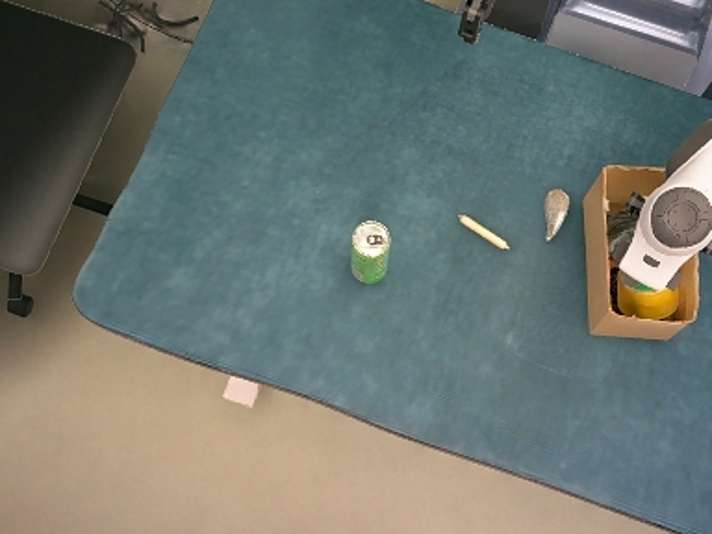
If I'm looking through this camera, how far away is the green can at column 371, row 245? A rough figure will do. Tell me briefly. It's about 1.6 meters away.
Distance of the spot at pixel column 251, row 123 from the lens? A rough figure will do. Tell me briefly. 1.8 meters from the camera.
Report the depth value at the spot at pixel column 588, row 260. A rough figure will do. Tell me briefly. The camera is 1.7 meters from the spot at pixel column 588, row 260.
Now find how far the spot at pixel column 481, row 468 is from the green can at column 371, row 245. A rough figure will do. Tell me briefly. It comes to 1.0 meters.
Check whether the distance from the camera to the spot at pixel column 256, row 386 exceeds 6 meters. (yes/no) No
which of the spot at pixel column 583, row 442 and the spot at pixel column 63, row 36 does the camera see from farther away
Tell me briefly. The spot at pixel column 63, row 36.
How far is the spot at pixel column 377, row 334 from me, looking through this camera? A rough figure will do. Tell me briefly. It's roughly 1.7 meters from the lens.
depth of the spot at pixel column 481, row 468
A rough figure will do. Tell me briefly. About 2.4 meters from the camera.
